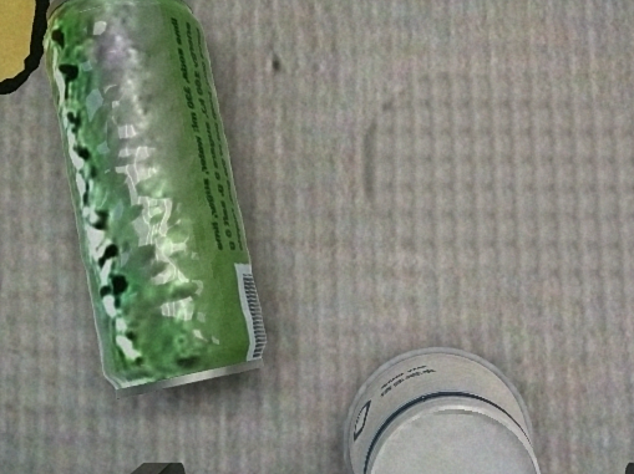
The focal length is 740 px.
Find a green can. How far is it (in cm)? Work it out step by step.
Position in the image: (133, 197)
Opposite edges: (71, 197), (231, 167)
Size in the image = sqrt((231 - 71)**2 + (197 - 167)**2) = 163 px
Real size ~ 5.5 cm
Distance = focal length * real size / size in the image = 740 * 5.5 / 163 = 25.0 cm
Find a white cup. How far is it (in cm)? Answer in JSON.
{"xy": [412, 464], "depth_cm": 21.5}
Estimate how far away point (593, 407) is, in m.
0.291
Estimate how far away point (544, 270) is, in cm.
29.6
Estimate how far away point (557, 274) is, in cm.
29.6
